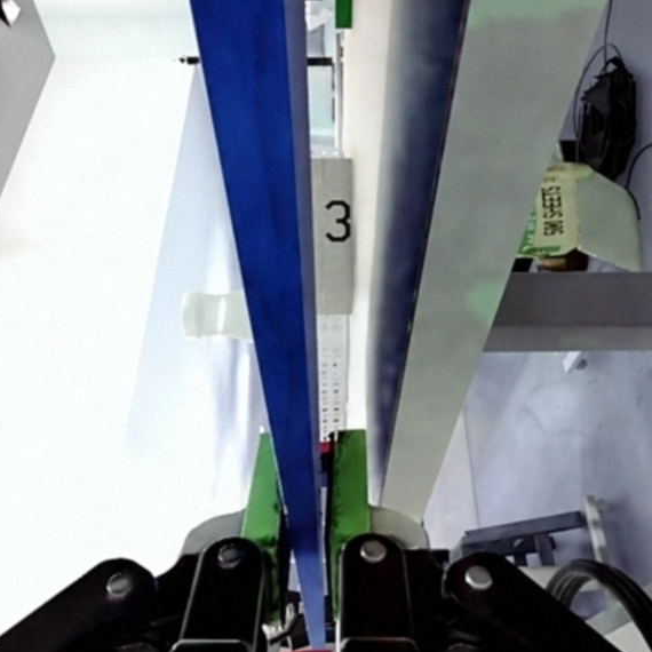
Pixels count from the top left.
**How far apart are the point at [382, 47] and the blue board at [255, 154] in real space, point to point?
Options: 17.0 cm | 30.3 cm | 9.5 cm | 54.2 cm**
17.0 cm

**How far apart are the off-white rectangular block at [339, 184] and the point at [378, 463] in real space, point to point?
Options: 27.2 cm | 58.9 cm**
27.2 cm

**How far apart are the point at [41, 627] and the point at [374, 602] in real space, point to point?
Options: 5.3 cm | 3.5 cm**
5.3 cm

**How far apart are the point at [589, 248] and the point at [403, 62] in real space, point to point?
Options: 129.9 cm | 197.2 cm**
197.2 cm

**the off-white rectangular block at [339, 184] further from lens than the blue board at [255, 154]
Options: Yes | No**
Yes

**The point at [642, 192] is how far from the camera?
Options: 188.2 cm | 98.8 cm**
188.2 cm

